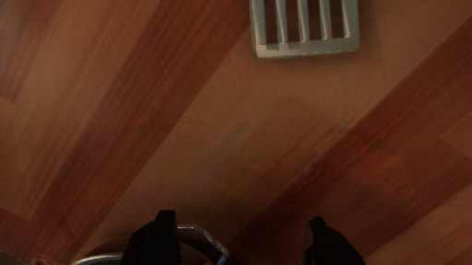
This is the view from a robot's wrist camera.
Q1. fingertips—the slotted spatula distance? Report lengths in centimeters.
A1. Looks like 6.0cm.

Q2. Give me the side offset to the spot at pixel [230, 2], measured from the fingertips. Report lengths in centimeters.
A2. 0.4cm to the left to line up with the spot at pixel [230, 2].

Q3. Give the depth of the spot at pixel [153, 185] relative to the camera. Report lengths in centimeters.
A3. Maybe 21.1cm.

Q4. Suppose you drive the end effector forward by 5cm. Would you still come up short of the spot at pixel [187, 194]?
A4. yes

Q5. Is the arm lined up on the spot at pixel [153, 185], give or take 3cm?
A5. no

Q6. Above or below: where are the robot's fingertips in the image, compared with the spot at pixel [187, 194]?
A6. The robot's fingertips appear below the spot at pixel [187, 194] in the image.

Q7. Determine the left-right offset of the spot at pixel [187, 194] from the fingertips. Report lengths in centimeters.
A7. For the spot at pixel [187, 194]: 2.5cm to the left.

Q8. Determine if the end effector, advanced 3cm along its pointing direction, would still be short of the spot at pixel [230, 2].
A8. yes

